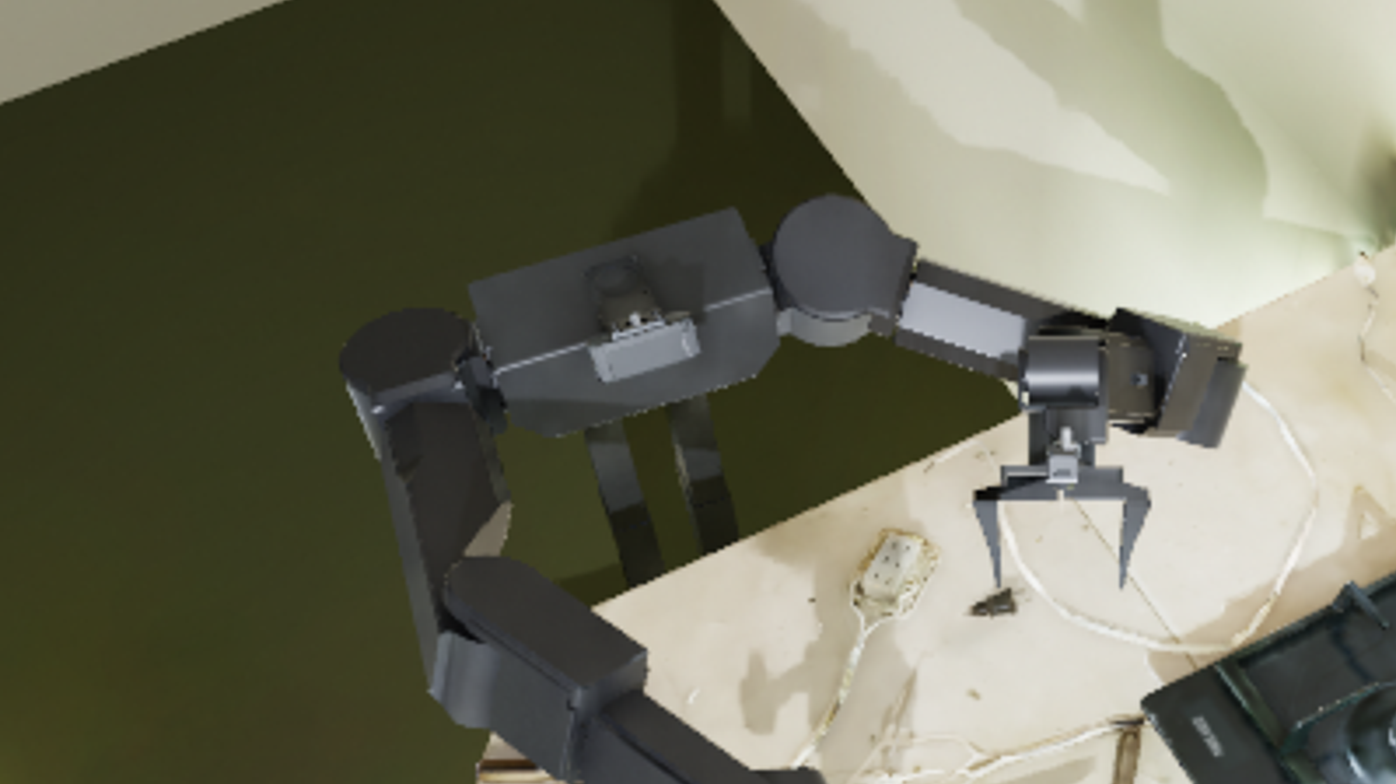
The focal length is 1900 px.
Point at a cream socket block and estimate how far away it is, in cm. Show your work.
Location: (907, 558)
Edges: (872, 611), (916, 534)
Size in the image = sqrt((916 - 872)^2 + (611 - 534)^2) = 89 px
True size: about 9.1 cm
Distance from the camera = focal length * true size / size in the image = 1900 * 9.1 / 89 = 194.3 cm
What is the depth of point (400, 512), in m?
1.601
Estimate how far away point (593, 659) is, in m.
1.432
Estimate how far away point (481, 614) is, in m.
1.438
